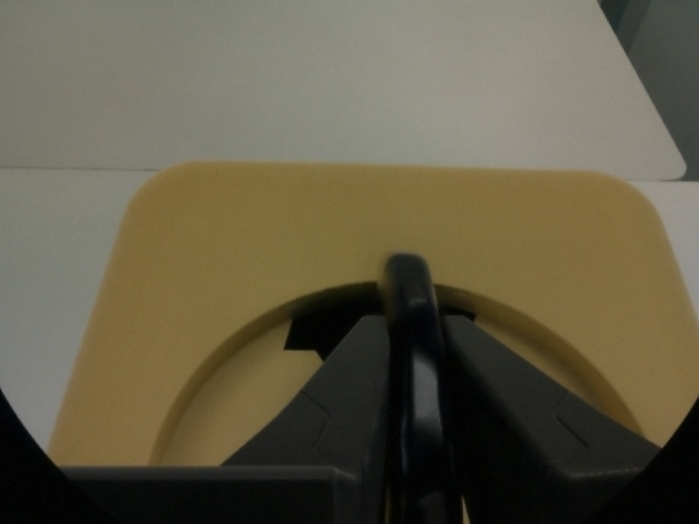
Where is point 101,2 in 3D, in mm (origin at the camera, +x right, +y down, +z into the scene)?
(-253, -265, 682)

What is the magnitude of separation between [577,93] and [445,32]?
0.494 ft

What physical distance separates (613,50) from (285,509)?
72.3 cm

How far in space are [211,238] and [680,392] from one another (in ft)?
0.422

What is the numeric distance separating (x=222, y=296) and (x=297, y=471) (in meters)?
0.131

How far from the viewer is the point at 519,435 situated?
7.9cm

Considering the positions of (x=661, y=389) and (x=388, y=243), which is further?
(x=388, y=243)

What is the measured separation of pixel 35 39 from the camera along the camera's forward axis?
63.2cm

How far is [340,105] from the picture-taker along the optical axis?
0.591 meters

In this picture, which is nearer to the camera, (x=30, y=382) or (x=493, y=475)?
(x=493, y=475)

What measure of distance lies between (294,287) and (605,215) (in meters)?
0.094

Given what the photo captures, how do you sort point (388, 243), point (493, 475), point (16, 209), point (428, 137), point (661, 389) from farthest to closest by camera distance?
point (428, 137)
point (16, 209)
point (388, 243)
point (661, 389)
point (493, 475)

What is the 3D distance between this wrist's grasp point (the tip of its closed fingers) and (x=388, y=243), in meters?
0.067

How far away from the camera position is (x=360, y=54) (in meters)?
0.647

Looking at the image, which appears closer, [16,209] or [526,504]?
[526,504]

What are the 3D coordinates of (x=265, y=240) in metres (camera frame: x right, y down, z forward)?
(-0.024, -0.006, 0.188)

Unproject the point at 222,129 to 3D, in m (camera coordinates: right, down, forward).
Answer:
(-0.107, -0.111, 0.560)

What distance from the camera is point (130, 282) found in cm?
18.2

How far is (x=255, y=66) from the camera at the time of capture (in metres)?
0.624

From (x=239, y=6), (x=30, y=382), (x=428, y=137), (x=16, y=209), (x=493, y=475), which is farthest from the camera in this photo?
(x=239, y=6)

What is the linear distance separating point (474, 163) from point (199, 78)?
0.260m

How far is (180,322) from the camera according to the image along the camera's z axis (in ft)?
0.562

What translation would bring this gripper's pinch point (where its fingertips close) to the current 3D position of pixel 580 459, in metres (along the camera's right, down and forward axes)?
(0.014, 0.006, -0.052)

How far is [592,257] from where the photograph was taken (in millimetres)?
187

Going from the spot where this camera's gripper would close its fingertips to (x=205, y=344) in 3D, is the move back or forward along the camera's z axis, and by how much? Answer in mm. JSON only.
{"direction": "forward", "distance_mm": 44}

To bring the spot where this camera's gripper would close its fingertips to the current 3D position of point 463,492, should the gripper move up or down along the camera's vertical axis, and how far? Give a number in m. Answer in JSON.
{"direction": "down", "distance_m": 0.021}

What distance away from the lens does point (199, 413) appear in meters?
0.165
